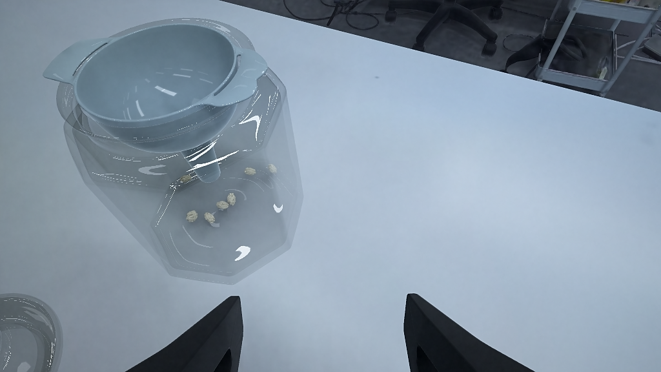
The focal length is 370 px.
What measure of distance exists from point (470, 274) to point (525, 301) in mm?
37

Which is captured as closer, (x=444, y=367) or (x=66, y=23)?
(x=444, y=367)

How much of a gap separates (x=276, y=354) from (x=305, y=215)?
10.3 cm

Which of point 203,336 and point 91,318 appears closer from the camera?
point 203,336

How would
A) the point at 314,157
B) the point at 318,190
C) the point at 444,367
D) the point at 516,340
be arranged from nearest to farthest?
the point at 444,367 < the point at 516,340 < the point at 318,190 < the point at 314,157

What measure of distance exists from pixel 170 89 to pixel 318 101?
17.2cm

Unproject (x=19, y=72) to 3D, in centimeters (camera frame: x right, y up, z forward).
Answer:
(-35.5, 12.9, 42.1)

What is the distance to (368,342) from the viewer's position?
0.764 feet

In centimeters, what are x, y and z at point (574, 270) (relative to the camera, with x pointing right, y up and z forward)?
(16.9, -5.9, 25.5)

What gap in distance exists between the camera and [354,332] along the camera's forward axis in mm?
237

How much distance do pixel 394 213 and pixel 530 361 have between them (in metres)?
0.128

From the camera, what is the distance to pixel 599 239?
269mm

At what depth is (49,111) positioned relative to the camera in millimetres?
378

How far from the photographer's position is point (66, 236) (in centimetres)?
28.9

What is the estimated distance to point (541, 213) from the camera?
0.930 feet

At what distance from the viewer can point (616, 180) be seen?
29.9 centimetres

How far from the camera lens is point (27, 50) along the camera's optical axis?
0.448 meters
